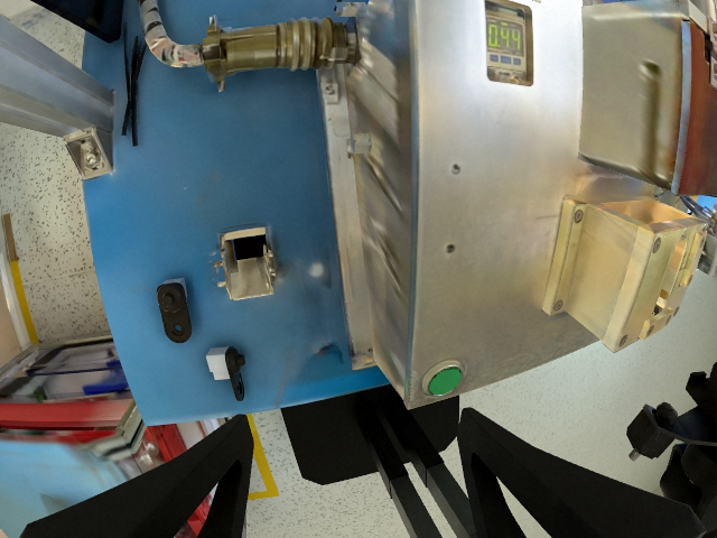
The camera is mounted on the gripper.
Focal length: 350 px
What is the depth value of the black white component near <219, 358>? No need to be exact. Close to 11 inches.
What is the depth value of the thin black strips near <132, 119>? No need to be exact. Close to 9 inches.
What is the depth value of pixel <657, 287>? No need to be exact. Close to 6 inches.
What is the depth value of the metal machine near <593, 269>? No need to be exact. Close to 7 inches.
What is the depth value of pixel <661, 409>? No need to be exact. Close to 6 inches.
What is the depth value of pixel <380, 343>? No need to be exact. Close to 11 inches.
